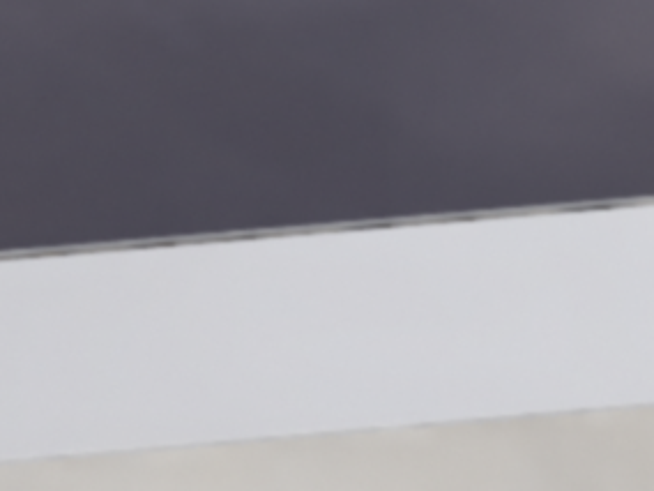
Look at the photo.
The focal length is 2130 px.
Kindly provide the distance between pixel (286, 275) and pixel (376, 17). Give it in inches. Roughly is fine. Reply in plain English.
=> Close to 2 inches.
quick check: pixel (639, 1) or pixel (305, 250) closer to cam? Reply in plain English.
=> Pretty sure it's pixel (305, 250).
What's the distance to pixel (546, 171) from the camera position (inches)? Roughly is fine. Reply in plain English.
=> Depth: 5 inches.
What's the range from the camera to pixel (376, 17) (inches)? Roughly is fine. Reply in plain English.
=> It's about 5 inches away.
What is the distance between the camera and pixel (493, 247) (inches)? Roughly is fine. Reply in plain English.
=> It's roughly 3 inches from the lens.
